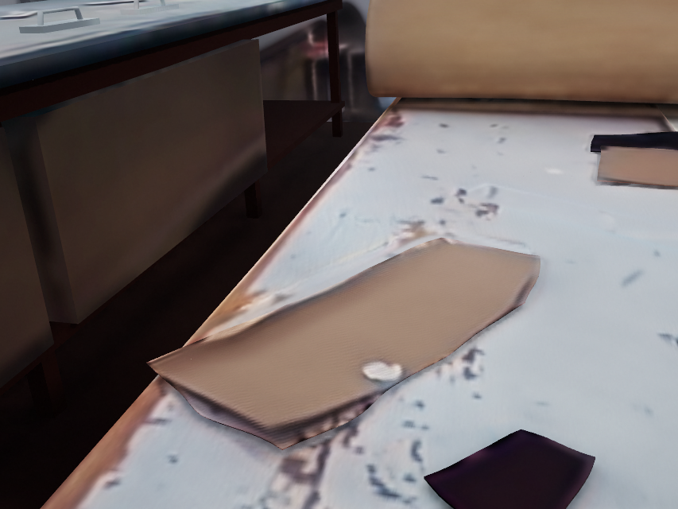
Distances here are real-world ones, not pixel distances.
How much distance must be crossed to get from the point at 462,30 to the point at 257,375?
23.88 inches

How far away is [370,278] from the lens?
1.370 ft

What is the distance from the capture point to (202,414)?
301 mm

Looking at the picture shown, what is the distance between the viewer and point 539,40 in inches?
31.02

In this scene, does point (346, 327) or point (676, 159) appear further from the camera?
point (676, 159)

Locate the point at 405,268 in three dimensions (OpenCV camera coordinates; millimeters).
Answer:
(40, 8, 429)

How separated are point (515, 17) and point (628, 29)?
122mm

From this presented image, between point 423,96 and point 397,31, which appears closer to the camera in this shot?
point 397,31

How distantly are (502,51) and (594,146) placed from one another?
196mm

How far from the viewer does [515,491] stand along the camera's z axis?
25.0cm

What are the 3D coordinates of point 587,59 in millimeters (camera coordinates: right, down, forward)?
(272, -214, 773)

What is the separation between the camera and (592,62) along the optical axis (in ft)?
2.53

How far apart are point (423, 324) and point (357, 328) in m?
0.03

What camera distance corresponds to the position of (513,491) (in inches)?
9.81

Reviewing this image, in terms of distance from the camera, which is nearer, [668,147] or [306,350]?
[306,350]

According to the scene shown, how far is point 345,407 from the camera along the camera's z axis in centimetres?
30.1

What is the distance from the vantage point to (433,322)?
36.5 centimetres
